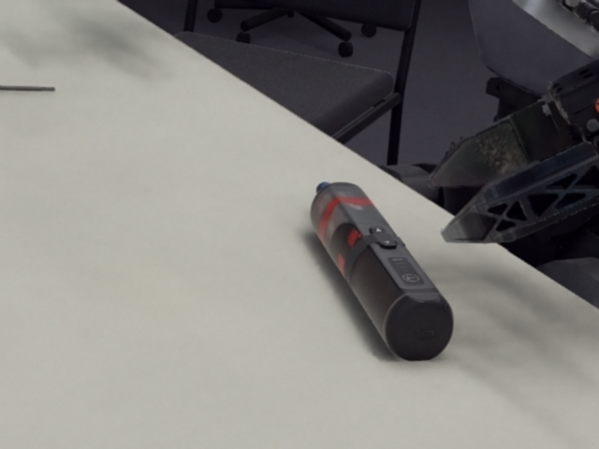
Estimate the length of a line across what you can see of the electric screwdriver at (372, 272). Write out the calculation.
Real size: about 3.4 cm
Edges: (351, 287), (408, 250)
Size in pixels = sqrt((408 - 351)^2 + (287 - 250)^2) = 68 px
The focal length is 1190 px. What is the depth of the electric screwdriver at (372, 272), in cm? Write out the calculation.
Distance = focal length * real size / size in pixels = 1190 * 3.4 / 68 = 59.5 cm
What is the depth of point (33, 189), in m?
0.70
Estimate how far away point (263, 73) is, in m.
2.10
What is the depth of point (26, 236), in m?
0.64
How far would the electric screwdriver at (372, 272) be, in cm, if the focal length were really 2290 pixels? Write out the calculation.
Distance = focal length * real size / size in pixels = 2290 * 3.4 / 68 = 114.5 cm
